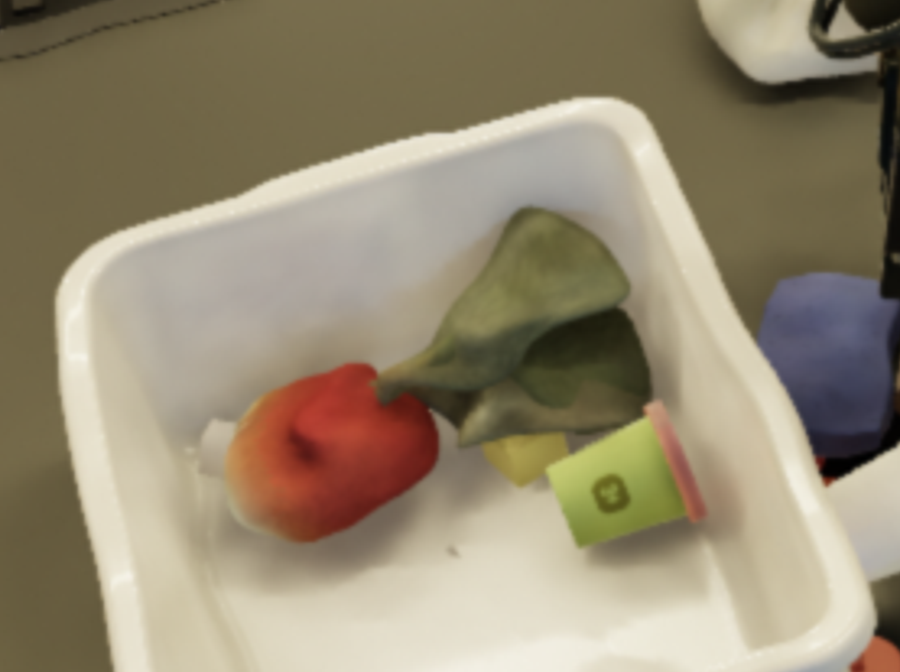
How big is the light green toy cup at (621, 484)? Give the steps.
Real span ≈ 4.8 cm
Edge pixels: (562, 508), (669, 465)
Apparent span = √((669 − 562)² + (508 − 465)²) = 115 px
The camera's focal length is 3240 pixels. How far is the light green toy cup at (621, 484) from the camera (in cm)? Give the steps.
Depth = focal length × real span ÷ apparent span = 3240 × 4.8 ÷ 115 = 135.2 cm
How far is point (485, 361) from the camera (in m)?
1.385
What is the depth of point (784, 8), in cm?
155.9
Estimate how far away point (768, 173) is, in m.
1.537
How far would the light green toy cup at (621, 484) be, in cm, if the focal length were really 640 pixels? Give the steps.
Depth = focal length × real span ÷ apparent span = 640 × 4.8 ÷ 115 = 26.7 cm
